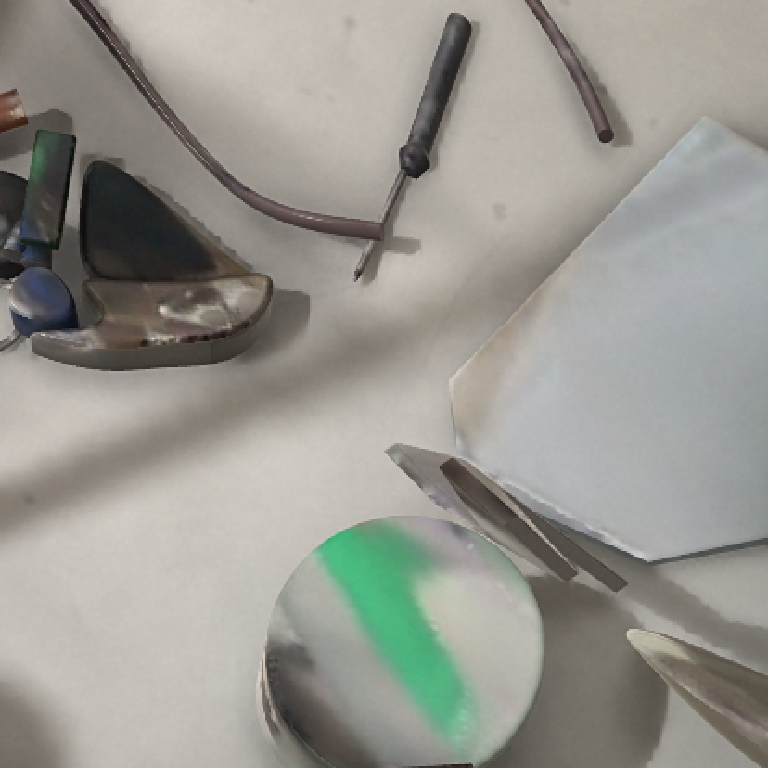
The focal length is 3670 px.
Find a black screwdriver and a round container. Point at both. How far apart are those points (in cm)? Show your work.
Black screwdriver: at (427, 134), depth ≈ 126.4 cm
Round container: at (345, 679), depth ≈ 112.7 cm
Offset in the image plane ≈ 17.3 cm
Depth offset = 126.4 - 112.7 = 13.7 cm
Distance = sqrt(offset in the image plane^2 + depth offset^2) = sqrt(17.3^2 + 13.7^2) = 22.1 cm
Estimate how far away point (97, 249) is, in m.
1.232
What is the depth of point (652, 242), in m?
1.241
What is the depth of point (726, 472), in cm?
120.3
